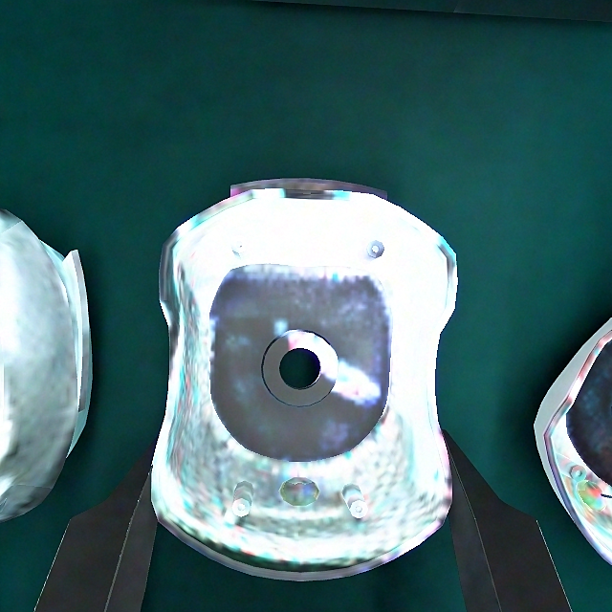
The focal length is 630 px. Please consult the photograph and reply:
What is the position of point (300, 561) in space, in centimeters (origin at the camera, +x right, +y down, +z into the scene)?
(-0.1, 5.8, 14.3)

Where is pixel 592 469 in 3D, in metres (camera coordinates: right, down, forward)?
(0.088, 0.050, 0.194)

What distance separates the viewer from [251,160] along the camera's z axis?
20.1 cm

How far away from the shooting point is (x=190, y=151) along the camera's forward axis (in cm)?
20.1

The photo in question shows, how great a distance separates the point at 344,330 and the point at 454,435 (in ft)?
0.18

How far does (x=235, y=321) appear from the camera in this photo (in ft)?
0.57

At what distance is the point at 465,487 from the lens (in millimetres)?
131

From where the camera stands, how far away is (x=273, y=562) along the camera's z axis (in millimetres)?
141

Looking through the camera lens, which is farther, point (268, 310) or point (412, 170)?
point (412, 170)

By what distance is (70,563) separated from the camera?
113 millimetres

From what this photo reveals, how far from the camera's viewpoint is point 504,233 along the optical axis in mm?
200

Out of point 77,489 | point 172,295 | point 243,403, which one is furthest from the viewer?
point 77,489

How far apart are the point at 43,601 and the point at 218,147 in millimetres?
139

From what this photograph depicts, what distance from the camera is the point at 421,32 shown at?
0.664 feet

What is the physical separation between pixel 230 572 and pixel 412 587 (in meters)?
0.06

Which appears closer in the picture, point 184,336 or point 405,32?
point 184,336

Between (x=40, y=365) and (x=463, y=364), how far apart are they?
0.12 metres
